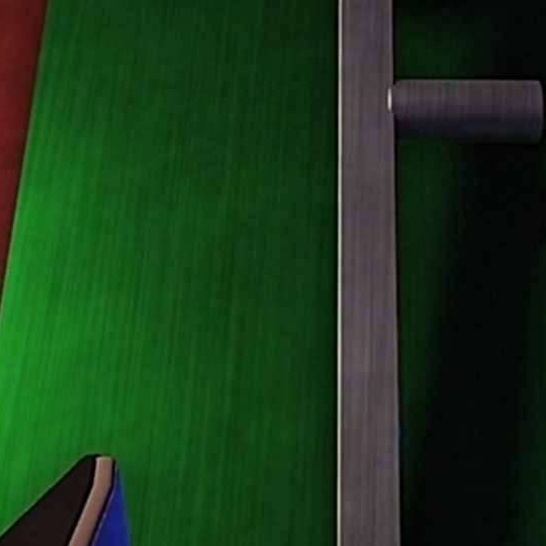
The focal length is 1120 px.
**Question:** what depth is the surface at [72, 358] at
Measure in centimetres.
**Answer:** 16.7 centimetres

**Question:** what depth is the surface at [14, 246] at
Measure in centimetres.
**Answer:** 17.5 centimetres

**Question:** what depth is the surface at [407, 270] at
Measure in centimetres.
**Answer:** 16.9 centimetres

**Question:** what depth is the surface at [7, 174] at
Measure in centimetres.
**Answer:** 20.1 centimetres

